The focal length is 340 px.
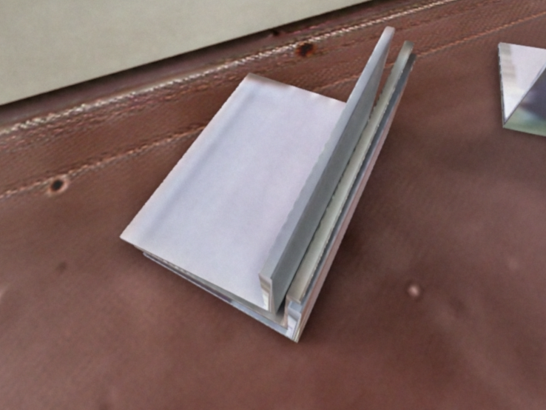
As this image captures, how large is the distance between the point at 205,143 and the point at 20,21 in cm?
5.7

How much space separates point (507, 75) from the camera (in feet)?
0.324

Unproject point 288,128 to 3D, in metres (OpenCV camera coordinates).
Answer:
(0.004, -0.020, 0.085)

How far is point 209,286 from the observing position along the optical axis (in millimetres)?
70

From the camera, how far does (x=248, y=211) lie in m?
0.074

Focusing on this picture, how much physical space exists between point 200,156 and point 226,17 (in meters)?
0.052

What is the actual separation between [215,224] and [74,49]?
0.069 m

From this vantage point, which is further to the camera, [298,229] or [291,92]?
[291,92]

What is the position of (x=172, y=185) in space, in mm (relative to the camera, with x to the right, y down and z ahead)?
(-23, -5, 78)

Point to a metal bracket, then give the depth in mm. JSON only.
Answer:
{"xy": [194, 221], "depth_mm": 73}

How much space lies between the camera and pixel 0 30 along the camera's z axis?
0.080 metres

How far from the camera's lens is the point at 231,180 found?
0.256 ft

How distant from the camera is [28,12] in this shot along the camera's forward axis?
80 mm

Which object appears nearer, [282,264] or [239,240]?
[282,264]

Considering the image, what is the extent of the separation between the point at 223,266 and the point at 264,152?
0.029 m

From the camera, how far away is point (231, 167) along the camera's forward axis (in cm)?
8.0

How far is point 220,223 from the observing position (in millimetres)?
73
